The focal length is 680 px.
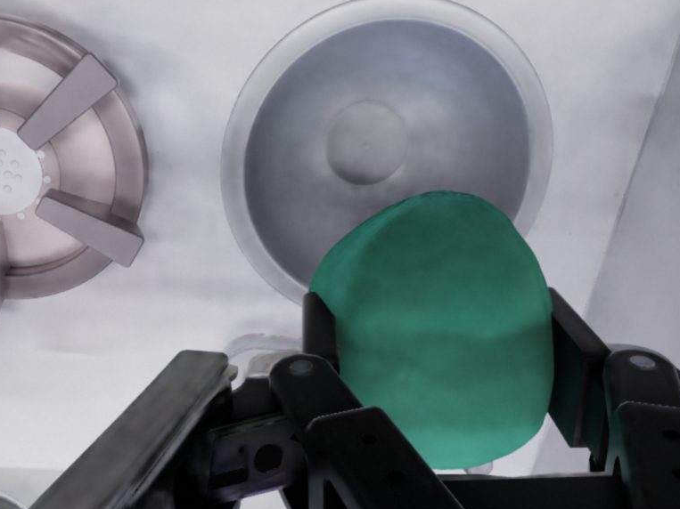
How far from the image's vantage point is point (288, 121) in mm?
365

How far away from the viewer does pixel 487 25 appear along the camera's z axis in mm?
314

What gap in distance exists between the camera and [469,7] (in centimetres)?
31.1

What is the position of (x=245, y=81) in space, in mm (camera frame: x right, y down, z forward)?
(-43, -79, 308)

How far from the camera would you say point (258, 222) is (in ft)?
1.143

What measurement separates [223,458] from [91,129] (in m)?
0.227

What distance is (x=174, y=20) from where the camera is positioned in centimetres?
29.4

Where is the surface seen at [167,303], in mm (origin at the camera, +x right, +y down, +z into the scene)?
(-89, 25, 344)

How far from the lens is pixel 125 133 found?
29.8cm

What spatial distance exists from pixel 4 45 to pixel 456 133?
0.231 meters

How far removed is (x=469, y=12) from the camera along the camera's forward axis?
311 mm

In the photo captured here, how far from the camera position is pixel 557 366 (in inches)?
5.81

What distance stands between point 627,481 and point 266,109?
0.280 metres

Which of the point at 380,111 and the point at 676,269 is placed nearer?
the point at 676,269

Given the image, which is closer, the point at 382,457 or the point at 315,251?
the point at 382,457

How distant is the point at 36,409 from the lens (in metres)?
0.356

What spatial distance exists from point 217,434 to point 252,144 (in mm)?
244

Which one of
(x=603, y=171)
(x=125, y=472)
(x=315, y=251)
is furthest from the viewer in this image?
(x=315, y=251)

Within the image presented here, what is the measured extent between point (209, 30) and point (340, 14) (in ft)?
0.190

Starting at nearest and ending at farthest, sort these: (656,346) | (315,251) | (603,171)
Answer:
(656,346) < (603,171) < (315,251)

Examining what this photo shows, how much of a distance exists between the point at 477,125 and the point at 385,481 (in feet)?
1.020

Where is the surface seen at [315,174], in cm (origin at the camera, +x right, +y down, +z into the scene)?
(-1.5, -4.6, 39.0)
